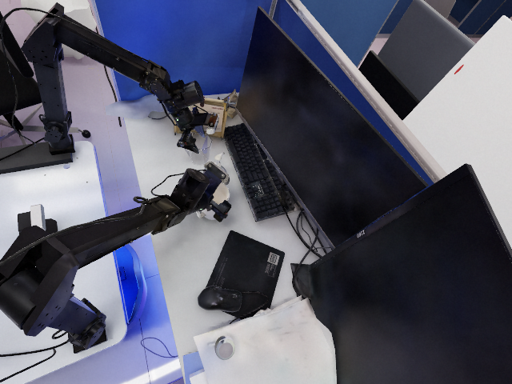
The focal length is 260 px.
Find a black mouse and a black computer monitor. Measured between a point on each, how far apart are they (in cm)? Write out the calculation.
Black mouse: at (218, 300), depth ≈ 71.5 cm
Black computer monitor: at (364, 164), depth ≈ 57.5 cm
Gap in the image plane ≈ 50.1 cm
Depth gap = 71.5 − 57.5 = 14.0 cm
Straight-line distance = √(gap in the image plane² + depth gap²) = √(50.1² + 14.0²) = 52.0 cm
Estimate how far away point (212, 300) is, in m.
0.713
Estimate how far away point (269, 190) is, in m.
0.938
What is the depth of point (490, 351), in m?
0.322
